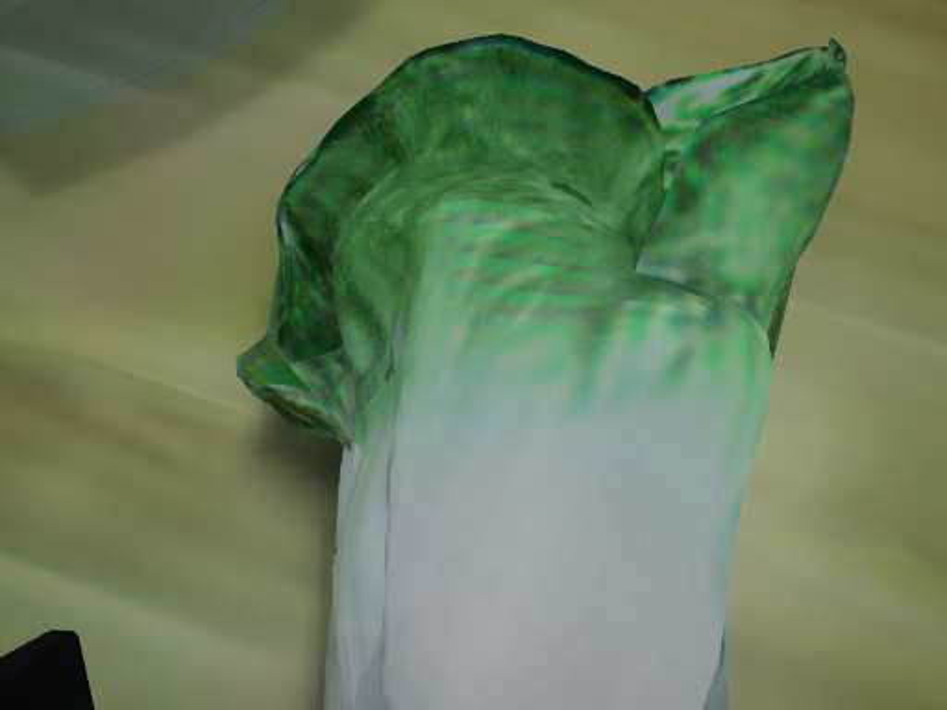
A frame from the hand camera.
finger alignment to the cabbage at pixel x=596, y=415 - 13 mm right / 3 mm up
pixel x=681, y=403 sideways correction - 27 mm right
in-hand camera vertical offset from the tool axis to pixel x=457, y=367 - 5 mm up
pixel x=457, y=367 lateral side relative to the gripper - left
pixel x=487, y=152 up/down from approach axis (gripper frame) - 35 mm up
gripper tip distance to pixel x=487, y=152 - 112 mm
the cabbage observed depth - 161 mm
